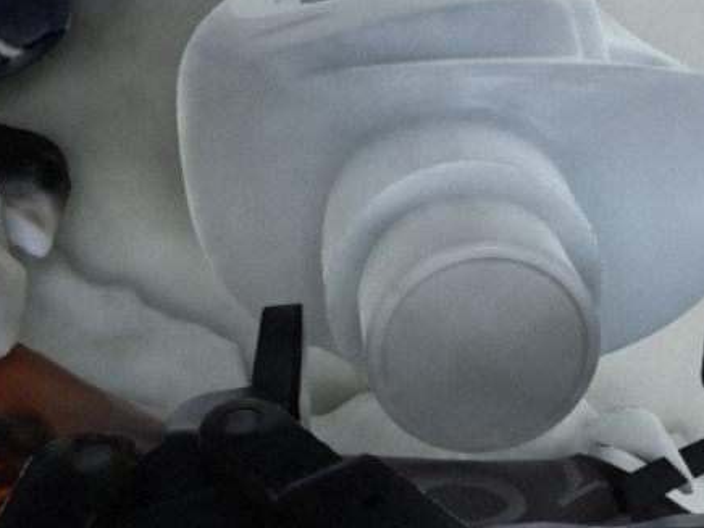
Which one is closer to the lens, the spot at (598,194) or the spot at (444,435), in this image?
spot at (444,435)
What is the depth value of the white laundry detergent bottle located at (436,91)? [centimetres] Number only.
20.1
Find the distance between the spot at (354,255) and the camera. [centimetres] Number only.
18.0
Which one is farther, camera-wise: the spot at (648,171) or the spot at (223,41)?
spot at (223,41)
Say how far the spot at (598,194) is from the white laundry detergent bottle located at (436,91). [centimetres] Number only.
4.6
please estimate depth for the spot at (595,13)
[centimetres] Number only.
28.7
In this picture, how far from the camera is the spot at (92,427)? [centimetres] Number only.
32.5
